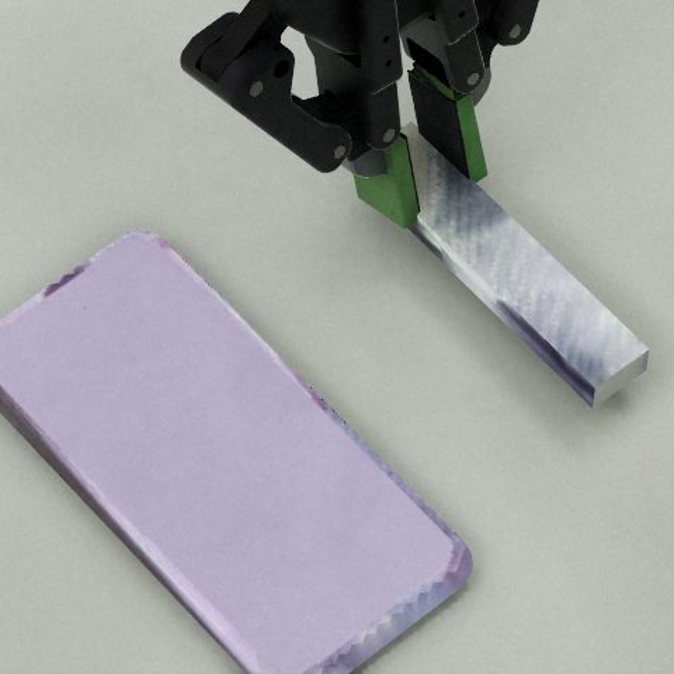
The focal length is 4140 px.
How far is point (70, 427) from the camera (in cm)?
124.4
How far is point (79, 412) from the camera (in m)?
1.247
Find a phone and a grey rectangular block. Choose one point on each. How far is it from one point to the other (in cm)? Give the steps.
Phone: at (201, 398), depth ≈ 125.2 cm
Grey rectangular block: at (573, 344), depth ≈ 125.3 cm
Offset across the image ≈ 11.4 cm
Depth offset = 125.3 - 125.2 = 0.1 cm
Straight-line distance = √(offset across the image² + depth offset²) = √(11.4² + 0.1²) = 11.4 cm
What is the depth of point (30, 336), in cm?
126.1
